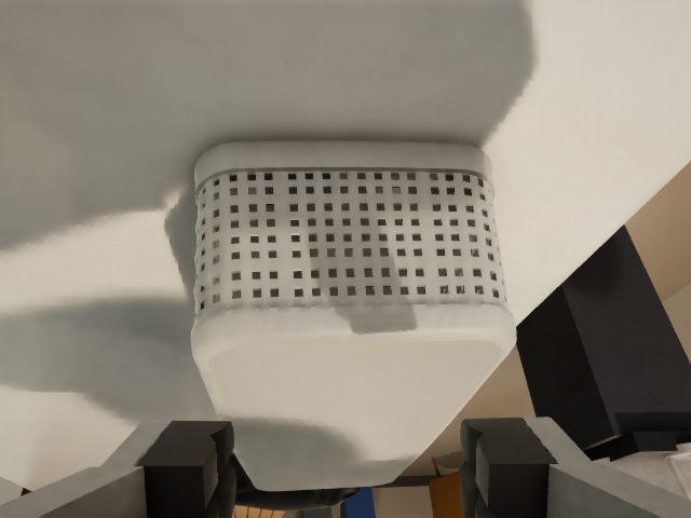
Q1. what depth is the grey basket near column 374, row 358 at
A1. Depth: 131 millimetres.

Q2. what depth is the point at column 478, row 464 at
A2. Depth: 72 millimetres.

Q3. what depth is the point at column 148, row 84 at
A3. Depth: 128 millimetres.

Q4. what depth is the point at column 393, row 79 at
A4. Depth: 131 millimetres.

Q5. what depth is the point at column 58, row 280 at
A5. Depth: 203 millimetres.

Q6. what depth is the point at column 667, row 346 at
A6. Depth: 606 millimetres.

